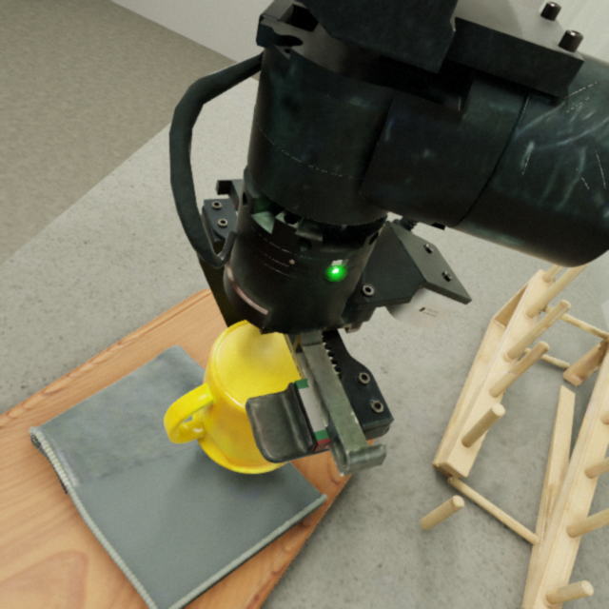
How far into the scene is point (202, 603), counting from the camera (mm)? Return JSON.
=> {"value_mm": 304}
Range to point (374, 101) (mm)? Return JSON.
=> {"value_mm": 131}
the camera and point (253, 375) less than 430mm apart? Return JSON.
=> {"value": true}
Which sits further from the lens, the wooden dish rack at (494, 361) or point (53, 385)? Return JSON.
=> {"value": "wooden dish rack at (494, 361)"}
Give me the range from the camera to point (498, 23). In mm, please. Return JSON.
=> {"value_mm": 125}
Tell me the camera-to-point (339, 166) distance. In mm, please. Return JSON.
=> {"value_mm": 146}
